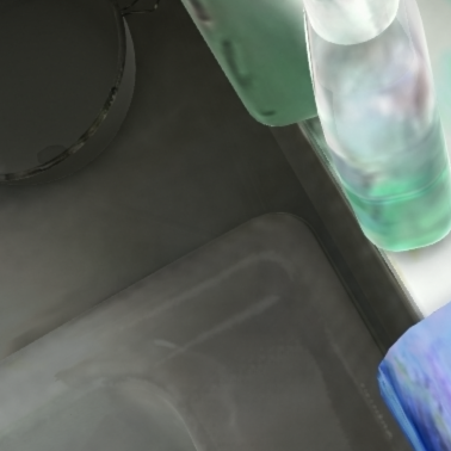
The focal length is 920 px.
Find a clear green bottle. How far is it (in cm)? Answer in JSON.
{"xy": [397, 100], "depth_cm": 28.7}
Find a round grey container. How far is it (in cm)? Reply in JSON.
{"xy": [39, 50], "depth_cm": 78.7}
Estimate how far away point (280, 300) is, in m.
0.655
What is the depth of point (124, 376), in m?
0.664
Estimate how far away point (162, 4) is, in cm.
80.7
